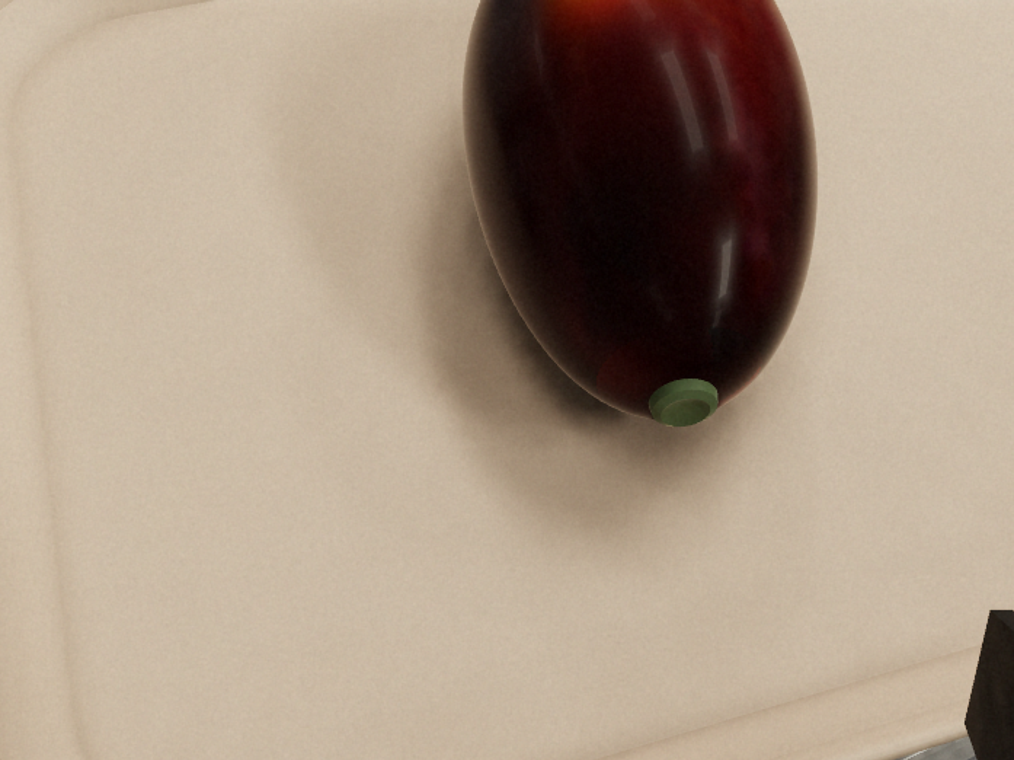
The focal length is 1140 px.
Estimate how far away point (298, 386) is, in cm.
23.0
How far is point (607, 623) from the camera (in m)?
0.20
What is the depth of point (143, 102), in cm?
27.5
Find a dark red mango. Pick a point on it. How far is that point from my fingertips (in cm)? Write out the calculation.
Where the fingertips would meet: at (399, 687), depth: about 8.3 cm
Dark red mango: at (617, 265), depth: about 18.7 cm
Forward = object depth - fingertip depth = 18.7 - 8.3 = 10.4 cm
Right of the fingertips: about 3.0 cm
Down from the fingertips: about -4.5 cm
Straight-line distance = sqrt(forward^2 + right^2 + down^2) = sqrt(10.4^2 + 3.0^2 + (-4.5)^2) = 11.7 cm
